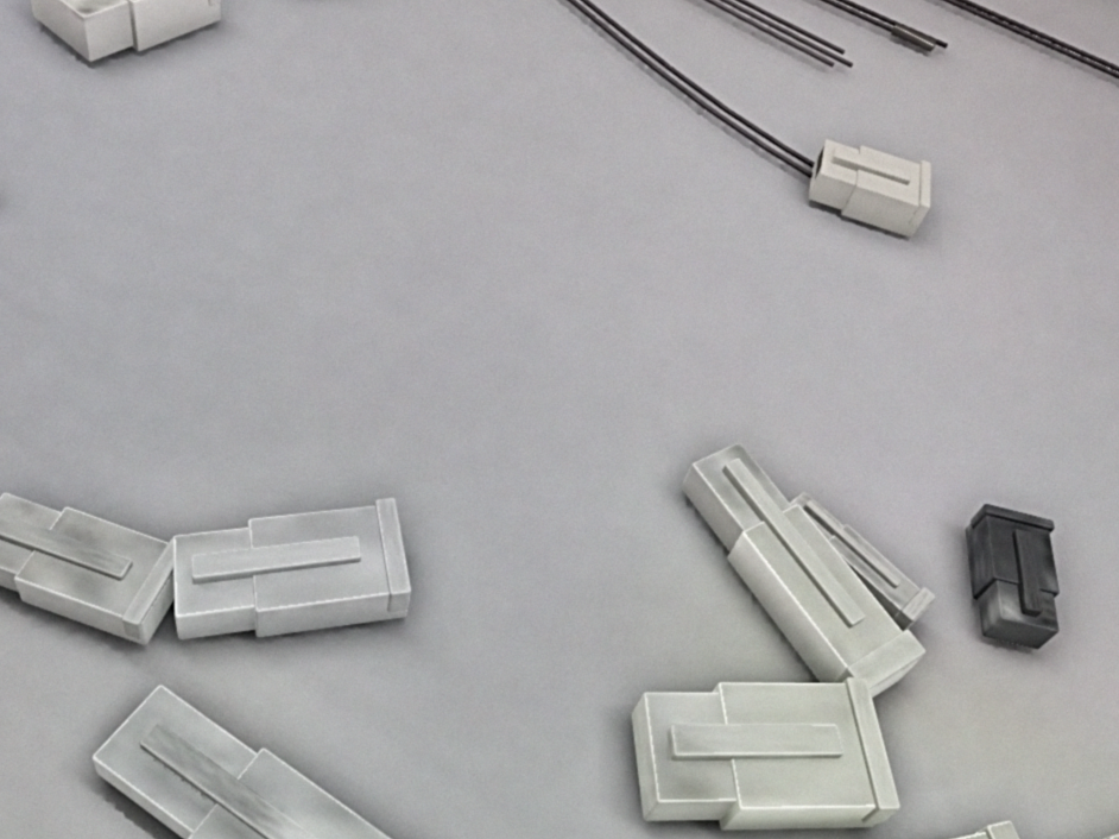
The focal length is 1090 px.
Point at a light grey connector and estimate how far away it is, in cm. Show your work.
Pixel: (96, 578)
Edges: (52, 611), (87, 514)
Size in the image = sqrt((87 - 52)**2 + (611 - 514)**2) = 103 px
Physical size ~ 1.1 cm
Depth = focal length * physical size / size in the image = 1090 * 1.1 / 103 = 11.6 cm
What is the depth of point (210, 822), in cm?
10.2
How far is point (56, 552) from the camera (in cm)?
11.5
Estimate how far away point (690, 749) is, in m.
0.112
